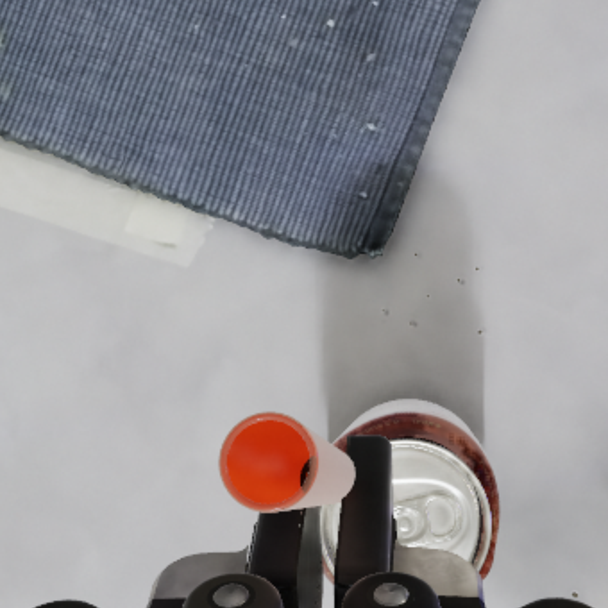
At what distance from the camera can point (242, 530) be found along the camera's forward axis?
0.498 metres

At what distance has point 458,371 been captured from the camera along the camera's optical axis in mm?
491

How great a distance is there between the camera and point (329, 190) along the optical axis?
1.611 feet

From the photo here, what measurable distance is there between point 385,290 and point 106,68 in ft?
0.489

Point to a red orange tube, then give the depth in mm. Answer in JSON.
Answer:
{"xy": [274, 478], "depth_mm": 138}

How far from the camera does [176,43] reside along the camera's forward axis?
499 mm

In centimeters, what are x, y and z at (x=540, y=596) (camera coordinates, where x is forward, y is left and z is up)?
(48.7, -9.8, -12.1)

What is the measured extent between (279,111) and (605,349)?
0.168m

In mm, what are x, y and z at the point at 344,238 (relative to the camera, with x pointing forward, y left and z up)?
(491, -17, 27)

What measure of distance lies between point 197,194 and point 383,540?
13.88 inches

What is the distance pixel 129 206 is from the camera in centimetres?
50.3

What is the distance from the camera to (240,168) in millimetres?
495

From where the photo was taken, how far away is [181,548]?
1.639ft

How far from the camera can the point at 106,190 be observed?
0.504 metres

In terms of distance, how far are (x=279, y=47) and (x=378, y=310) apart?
4.63 inches
